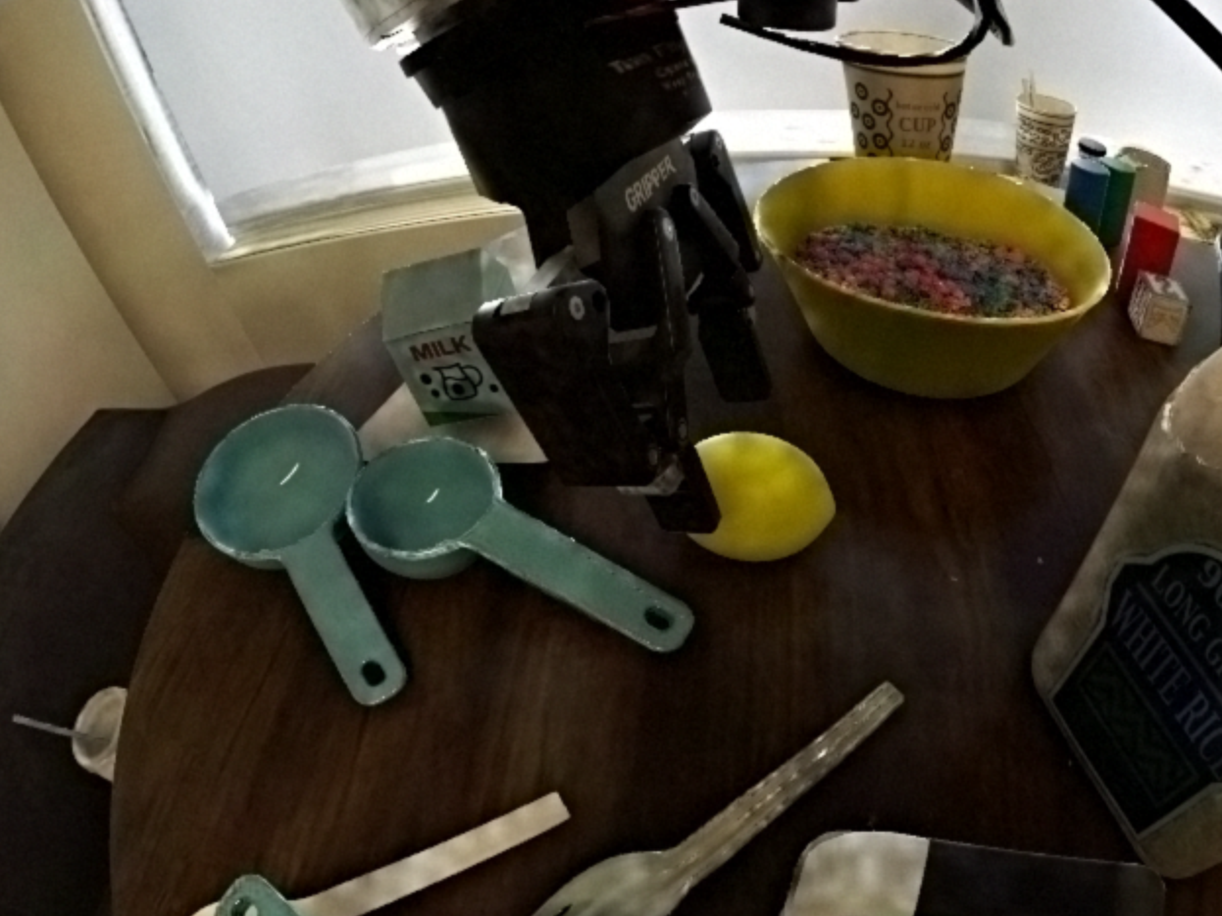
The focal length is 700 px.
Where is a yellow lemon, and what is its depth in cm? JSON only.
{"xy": [752, 487], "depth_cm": 22.2}
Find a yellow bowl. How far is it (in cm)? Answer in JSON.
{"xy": [954, 354], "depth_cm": 24.3}
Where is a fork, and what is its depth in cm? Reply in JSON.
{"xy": [624, 907], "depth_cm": 17.0}
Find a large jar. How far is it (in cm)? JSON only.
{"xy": [1201, 605], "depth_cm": 10.9}
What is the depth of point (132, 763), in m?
0.249
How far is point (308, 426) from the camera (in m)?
0.316
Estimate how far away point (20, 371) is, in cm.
108.4
